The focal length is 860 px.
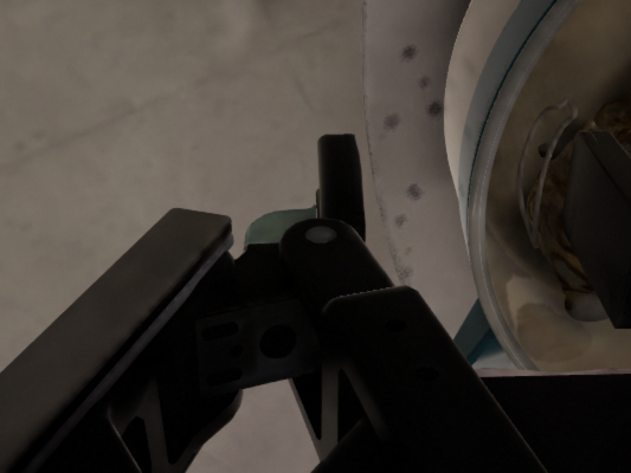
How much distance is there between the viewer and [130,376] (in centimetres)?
9.9

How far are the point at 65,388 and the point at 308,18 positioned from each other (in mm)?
711

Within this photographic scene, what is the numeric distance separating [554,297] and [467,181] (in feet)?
0.234

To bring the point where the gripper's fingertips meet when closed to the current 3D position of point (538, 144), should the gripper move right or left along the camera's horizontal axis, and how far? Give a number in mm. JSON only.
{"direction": "right", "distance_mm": 25}

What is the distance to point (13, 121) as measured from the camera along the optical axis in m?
0.817

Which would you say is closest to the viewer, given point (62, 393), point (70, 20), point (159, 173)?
point (62, 393)

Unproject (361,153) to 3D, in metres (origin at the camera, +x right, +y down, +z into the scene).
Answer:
(0.045, -0.081, 0.834)

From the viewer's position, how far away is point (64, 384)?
0.090m

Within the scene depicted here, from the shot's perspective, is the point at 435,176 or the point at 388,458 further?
the point at 435,176

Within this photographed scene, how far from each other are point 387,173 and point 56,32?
0.635 m

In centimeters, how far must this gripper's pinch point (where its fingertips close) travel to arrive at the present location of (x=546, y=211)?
4.3

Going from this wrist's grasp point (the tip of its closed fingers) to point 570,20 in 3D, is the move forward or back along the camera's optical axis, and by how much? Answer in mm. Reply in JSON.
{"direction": "forward", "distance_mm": 21}

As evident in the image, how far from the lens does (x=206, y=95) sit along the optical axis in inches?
31.66

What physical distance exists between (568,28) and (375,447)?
13.4 cm

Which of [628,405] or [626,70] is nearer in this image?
[628,405]

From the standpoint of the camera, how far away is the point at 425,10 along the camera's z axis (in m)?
0.195

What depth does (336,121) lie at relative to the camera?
2.683 feet

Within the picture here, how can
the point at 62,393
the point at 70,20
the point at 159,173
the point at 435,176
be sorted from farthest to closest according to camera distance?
the point at 159,173 > the point at 70,20 > the point at 435,176 > the point at 62,393

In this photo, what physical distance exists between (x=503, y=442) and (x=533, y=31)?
79 millimetres

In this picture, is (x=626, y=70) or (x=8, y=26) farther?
(x=8, y=26)

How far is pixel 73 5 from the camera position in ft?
2.497

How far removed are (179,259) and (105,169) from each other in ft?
2.488

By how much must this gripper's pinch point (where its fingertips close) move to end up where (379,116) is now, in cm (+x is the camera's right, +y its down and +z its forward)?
(-1.3, -1.6, 3.7)

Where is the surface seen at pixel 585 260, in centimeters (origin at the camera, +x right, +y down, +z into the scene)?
(5.0, 0.5, 16.0)

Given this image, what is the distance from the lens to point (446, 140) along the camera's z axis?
0.194 m

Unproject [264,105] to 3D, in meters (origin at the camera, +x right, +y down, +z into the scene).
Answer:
(-0.048, -0.123, 0.810)

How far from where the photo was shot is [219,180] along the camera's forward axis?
2.785 feet
